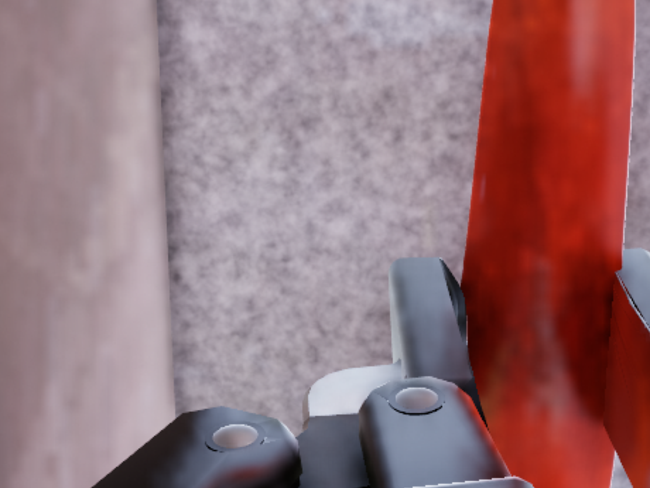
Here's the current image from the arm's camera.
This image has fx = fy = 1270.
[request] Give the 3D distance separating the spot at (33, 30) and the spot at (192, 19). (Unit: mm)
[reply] 65 millimetres
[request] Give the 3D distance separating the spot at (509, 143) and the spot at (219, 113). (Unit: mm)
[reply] 70 millimetres
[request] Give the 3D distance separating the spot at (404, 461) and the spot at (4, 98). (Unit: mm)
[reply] 57 millimetres
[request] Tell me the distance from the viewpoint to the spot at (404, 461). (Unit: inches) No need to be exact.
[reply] 5 inches
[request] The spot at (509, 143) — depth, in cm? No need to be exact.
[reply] 15 centimetres
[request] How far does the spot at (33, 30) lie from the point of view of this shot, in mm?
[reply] 144 millimetres
